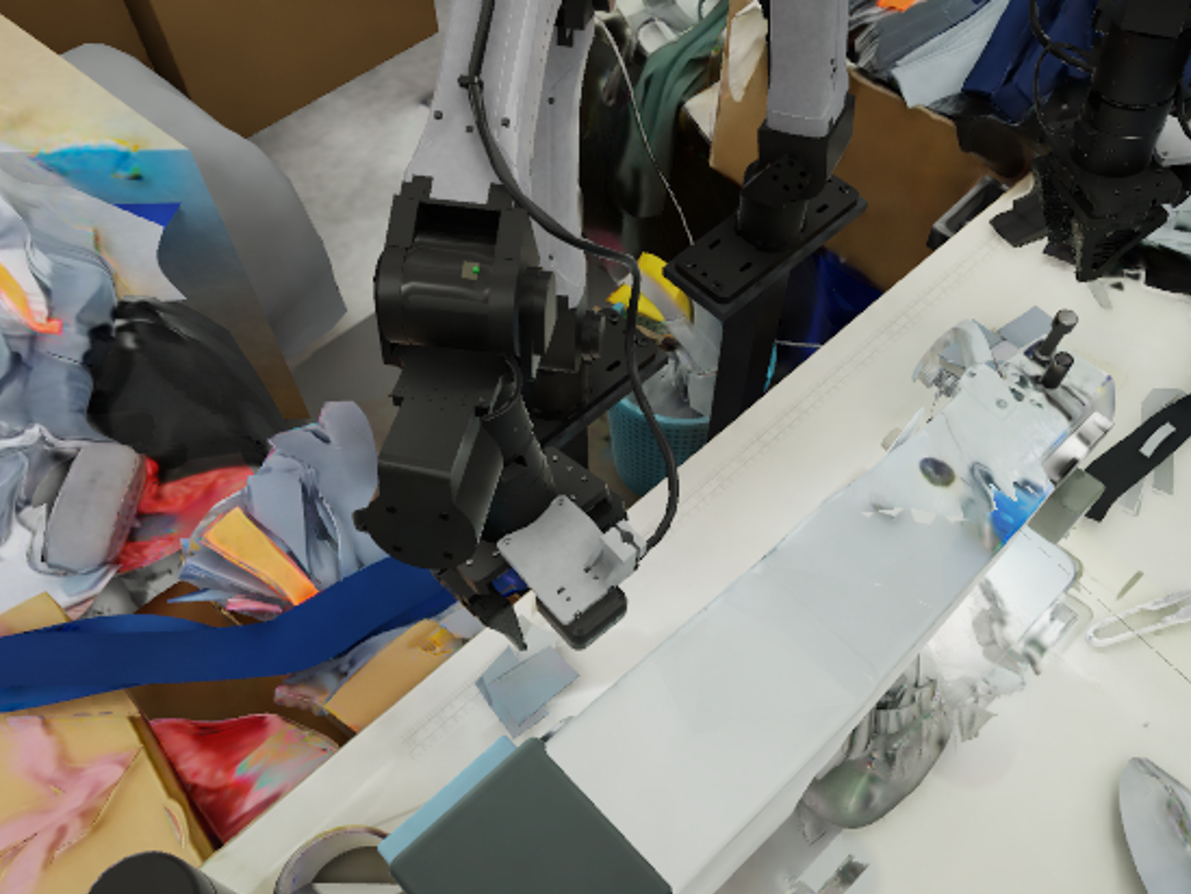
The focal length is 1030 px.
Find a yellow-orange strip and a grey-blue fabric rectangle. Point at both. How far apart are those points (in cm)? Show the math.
Yellow-orange strip: pixel (276, 565), depth ≈ 82.4 cm
Grey-blue fabric rectangle: pixel (530, 695), depth ≈ 77.9 cm
Difference in the image plane ≈ 22.9 cm
Depth difference = 82.4 - 77.9 = 4.5 cm
Straight-line distance = sqrt(difference in the image plane^2 + depth difference^2) = sqrt(22.9^2 + 4.5^2) = 23.3 cm
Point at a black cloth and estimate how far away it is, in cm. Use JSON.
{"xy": [170, 348], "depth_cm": 108.3}
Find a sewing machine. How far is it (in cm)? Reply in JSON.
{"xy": [699, 827], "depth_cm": 51.1}
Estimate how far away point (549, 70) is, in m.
0.639
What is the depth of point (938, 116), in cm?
109.1
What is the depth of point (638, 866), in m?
0.500
